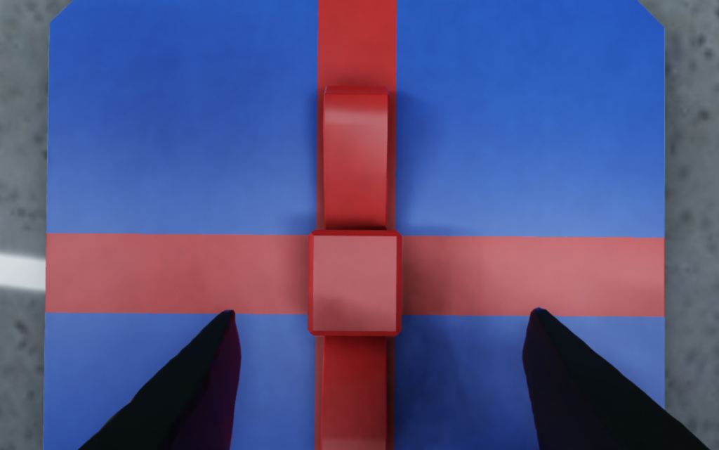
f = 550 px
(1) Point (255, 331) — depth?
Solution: Approximately 11.2 cm.
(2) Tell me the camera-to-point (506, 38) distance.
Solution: Somewhere near 11.2 cm.
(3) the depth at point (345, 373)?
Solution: Somewhere near 10.3 cm.
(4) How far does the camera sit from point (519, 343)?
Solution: Depth: 11.2 cm.
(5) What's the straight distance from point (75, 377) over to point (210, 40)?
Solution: Estimated: 7.3 cm.
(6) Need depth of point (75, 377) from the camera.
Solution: That's 11.1 cm.
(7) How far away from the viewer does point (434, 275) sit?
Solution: It's about 11.2 cm away.
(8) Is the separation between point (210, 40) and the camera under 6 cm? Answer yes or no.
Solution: No.
